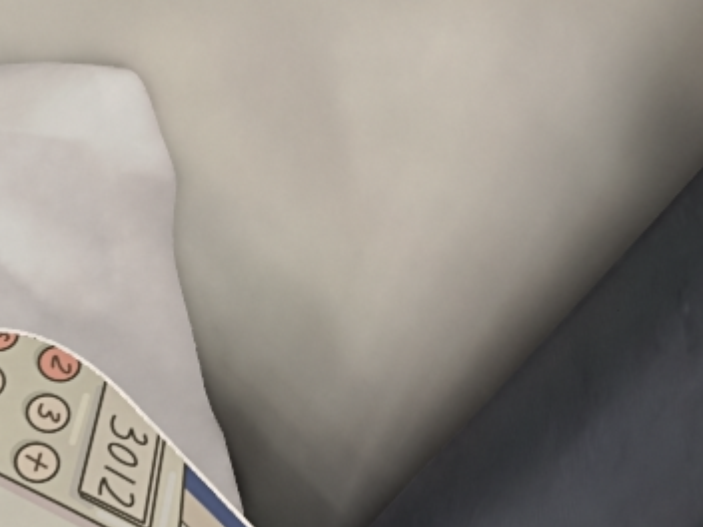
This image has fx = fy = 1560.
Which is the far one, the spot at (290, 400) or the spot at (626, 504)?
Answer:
The spot at (290, 400).
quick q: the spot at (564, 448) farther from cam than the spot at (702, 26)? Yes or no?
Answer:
Yes.
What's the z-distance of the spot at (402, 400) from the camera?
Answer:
About 94 cm.
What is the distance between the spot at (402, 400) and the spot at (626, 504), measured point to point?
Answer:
About 25 cm.
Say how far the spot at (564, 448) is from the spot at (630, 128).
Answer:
About 17 cm.
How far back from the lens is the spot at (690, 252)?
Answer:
About 69 cm.
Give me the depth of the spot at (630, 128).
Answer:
About 71 cm.
